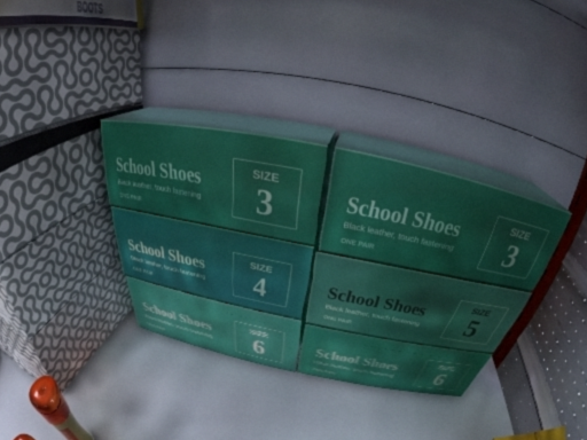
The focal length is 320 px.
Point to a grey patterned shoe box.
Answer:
(89,65)

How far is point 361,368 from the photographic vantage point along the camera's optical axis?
451 mm

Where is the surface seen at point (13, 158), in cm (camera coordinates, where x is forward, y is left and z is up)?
(25.0, 30.2, 7.2)

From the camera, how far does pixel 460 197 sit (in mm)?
315

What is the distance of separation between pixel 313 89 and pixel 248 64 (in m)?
0.10

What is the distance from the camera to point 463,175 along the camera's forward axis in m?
0.31

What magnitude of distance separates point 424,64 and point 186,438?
0.60 metres

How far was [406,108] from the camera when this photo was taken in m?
0.40

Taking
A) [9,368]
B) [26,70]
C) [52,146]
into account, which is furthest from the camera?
[9,368]

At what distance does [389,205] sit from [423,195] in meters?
0.04

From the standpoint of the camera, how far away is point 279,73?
1.383 feet

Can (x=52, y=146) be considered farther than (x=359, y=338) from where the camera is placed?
No

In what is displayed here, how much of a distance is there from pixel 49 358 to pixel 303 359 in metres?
0.39

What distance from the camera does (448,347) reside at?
406mm

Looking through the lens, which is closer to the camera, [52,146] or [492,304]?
[52,146]

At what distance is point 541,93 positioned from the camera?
33.7 centimetres

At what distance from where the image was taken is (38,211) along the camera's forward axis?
30.3 centimetres

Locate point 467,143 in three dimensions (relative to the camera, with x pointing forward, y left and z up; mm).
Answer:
(397, -242, 111)

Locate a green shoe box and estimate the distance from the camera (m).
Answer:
(228, 157), 0.347 m
